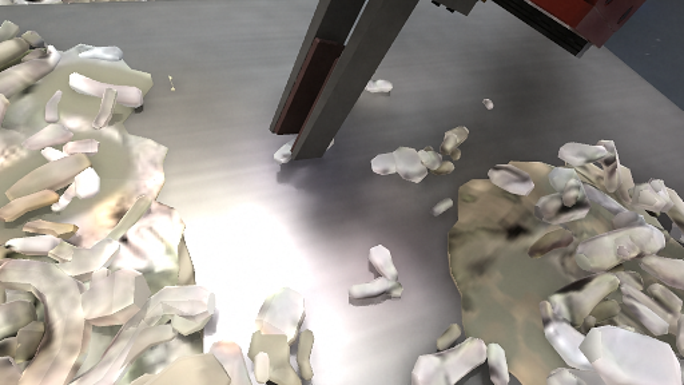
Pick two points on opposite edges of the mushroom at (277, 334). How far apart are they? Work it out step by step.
Real size: about 1.7 cm
Endpoints: (252, 333), (297, 336)
Apparent size = sqrt((297 - 252)^2 + (336 - 333)^2) = 45 px
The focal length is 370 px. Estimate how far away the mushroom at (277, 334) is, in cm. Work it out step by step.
Distance from the camera = focal length * real size / apparent size = 370 * 1.7 / 45 = 14.0 cm
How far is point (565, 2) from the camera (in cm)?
9.2
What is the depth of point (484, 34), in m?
0.336
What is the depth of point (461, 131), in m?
0.203
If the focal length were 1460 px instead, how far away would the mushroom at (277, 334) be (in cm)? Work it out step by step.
Distance from the camera = focal length * real size / apparent size = 1460 * 1.7 / 45 = 55.2 cm
